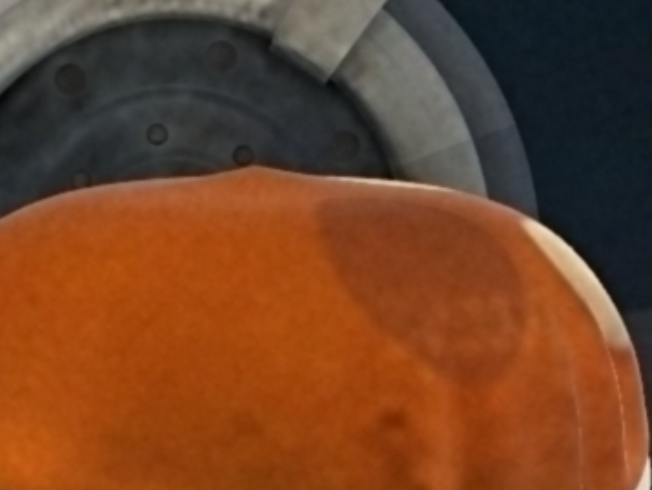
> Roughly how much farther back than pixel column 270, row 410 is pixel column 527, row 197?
~8.9 cm
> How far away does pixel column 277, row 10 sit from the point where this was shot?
~14.2 cm
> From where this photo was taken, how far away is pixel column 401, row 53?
~14.4 cm
